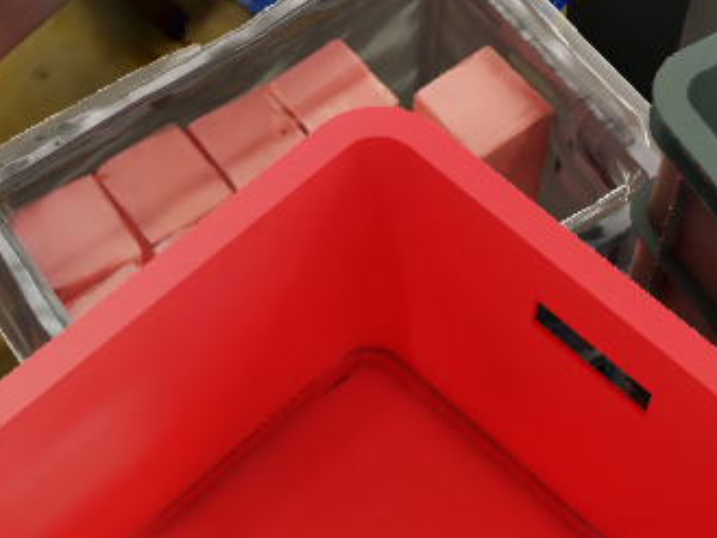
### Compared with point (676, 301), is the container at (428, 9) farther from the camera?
Yep

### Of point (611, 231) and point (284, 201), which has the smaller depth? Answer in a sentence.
Pretty sure it's point (284, 201).

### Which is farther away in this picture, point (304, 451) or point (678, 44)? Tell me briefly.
Probably point (678, 44).

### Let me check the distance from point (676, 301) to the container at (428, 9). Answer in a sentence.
That's roughly 70.0 centimetres.

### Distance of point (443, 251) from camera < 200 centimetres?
Yep

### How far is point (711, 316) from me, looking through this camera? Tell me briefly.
Roughly 107.4 centimetres from the viewpoint.

